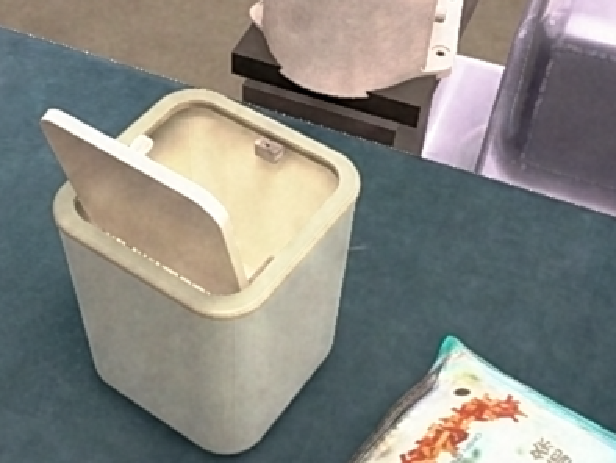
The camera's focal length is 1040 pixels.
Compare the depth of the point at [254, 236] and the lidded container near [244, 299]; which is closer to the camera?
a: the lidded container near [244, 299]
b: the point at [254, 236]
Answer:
a: the lidded container near [244, 299]
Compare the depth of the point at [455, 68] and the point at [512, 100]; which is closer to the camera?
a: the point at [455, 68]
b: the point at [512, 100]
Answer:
b: the point at [512, 100]
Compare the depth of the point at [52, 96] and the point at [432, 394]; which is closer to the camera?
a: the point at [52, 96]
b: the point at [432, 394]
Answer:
b: the point at [432, 394]
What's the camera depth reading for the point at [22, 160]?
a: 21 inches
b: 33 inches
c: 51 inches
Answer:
b: 33 inches
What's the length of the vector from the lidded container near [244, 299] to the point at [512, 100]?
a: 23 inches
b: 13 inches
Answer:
a: 23 inches
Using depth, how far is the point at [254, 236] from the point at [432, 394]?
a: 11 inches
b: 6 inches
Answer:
b: 6 inches
